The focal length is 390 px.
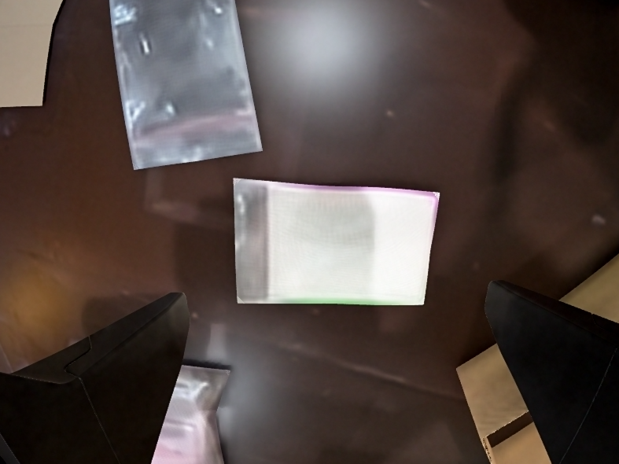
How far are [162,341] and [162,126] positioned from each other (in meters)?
0.081

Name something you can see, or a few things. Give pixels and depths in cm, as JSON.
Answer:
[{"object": "empty clear zip bag", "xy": [190, 23], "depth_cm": 12.4}]

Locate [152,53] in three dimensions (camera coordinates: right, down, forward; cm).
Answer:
(-5.6, -6.6, 12.6)

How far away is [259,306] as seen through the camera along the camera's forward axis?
15.2cm

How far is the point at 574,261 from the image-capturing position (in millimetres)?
152

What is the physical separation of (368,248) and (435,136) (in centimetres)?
4.9

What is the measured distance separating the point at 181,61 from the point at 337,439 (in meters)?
0.175

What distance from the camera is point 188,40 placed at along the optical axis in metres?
0.125

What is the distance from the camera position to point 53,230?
142mm

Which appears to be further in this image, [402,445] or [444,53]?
[402,445]

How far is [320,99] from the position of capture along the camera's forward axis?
0.135 m

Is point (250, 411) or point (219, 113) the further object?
point (250, 411)

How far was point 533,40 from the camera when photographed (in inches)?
5.11

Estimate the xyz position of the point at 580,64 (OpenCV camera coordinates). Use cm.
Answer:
(11.7, -7.4, 13.2)

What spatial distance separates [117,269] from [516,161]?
0.545 feet

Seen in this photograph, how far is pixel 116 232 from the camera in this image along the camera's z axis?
0.469 ft

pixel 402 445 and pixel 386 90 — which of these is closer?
pixel 386 90

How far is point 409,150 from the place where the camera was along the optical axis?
0.140 meters
